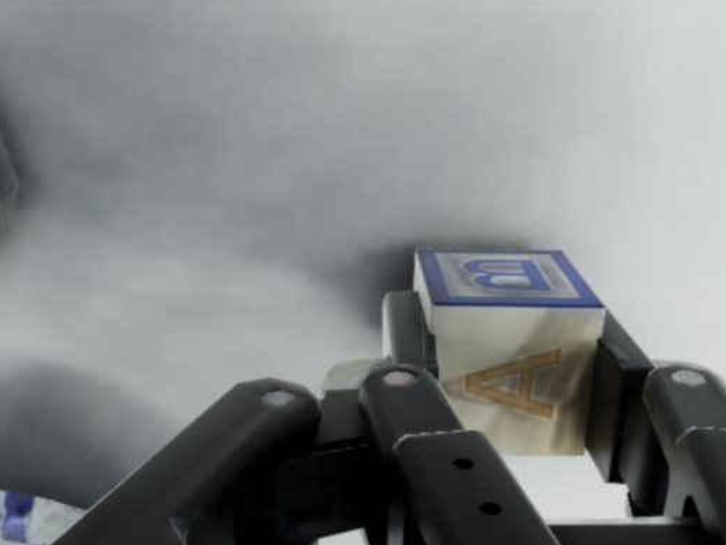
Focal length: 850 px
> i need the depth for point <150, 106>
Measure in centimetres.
16.8 cm
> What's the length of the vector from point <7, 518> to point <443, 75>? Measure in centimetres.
11.9 cm
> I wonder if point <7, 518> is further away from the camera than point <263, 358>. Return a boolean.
false
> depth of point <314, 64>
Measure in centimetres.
16.6 cm
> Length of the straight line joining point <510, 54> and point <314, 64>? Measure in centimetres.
3.8 cm
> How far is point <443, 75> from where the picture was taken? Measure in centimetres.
16.8 cm
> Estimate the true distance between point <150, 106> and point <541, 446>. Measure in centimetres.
10.0 cm
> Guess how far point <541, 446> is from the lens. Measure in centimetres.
15.5 cm
